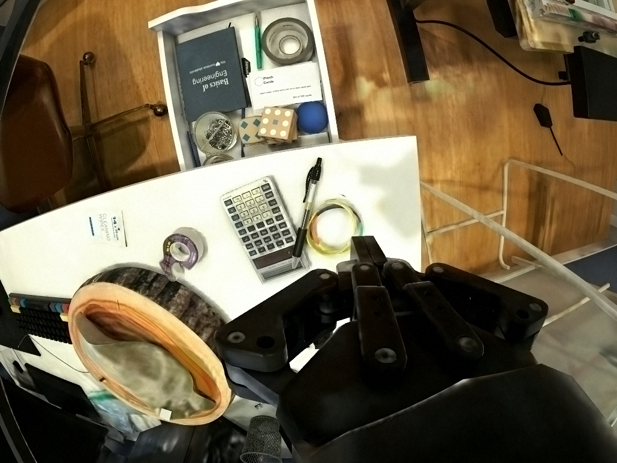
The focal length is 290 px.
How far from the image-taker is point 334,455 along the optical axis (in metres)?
0.038

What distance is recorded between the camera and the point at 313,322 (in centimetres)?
12.4

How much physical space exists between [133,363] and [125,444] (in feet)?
2.303

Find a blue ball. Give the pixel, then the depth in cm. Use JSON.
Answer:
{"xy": [305, 122], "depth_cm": 49.7}

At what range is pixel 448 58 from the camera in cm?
90.4

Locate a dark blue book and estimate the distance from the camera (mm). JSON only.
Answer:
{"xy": [209, 57], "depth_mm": 477}

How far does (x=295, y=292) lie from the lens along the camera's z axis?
4.23 inches

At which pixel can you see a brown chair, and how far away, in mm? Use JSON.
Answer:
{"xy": [28, 123], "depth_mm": 555}

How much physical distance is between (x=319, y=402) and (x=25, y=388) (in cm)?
140.9

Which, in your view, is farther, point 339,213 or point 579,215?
point 579,215

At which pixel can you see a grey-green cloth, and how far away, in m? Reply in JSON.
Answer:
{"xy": [138, 373], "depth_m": 0.338}

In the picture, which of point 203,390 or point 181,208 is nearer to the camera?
point 181,208

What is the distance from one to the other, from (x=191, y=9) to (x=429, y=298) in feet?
1.948

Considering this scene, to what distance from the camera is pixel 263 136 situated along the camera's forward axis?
0.482 metres

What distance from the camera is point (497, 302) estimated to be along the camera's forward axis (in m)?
0.094

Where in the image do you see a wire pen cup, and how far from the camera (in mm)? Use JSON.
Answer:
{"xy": [270, 423], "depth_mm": 506}

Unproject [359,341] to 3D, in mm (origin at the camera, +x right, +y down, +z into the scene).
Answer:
(16, 34, 82)

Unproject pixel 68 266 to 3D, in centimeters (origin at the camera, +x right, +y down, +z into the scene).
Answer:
(-44.9, 6.6, 40.0)

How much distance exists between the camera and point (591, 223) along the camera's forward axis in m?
1.145

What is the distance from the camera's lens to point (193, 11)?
15.58 inches

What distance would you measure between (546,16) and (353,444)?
1.738 feet

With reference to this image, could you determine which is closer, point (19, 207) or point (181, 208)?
point (181, 208)
